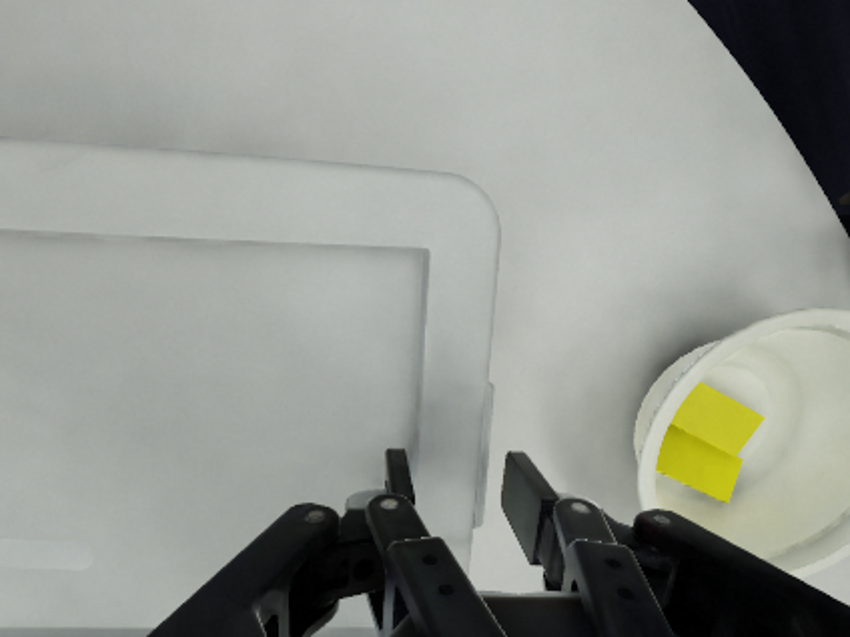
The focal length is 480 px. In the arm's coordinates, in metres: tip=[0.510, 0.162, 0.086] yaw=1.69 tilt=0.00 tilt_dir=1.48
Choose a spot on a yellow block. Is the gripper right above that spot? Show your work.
Yellow block: pixel (700, 413)
Going straight down, the gripper lands at: (450, 465)
Error right in the picture ≈ 0.169 m
Error up in the picture ≈ -0.009 m, ignoring height (the point only appears above the landing spot because of the viewpoint)
Picture right, in the arm's axes = (cos(yaw), sin(yaw)) = (cos(1.69), sin(1.69)) = (-0.119, 0.993)
Picture up, in the arm's axes = (-sin(yaw), cos(yaw)) = (-0.993, -0.119)
Move = error right · picture right + error up · picture up = 0.169 · (-0.119, 0.993) + (-0.009) · (-0.993, -0.119) = (-0.011, 0.169) m
Goal = tip + move = (0.510, 0.162) + (-0.011, 0.169) = (0.499, 0.331) m
Length of the move = √((-0.011)² + 0.169²) = 0.169 m
Lined up (within 0.02 m)? 0.169 ≥ 0.02, so no
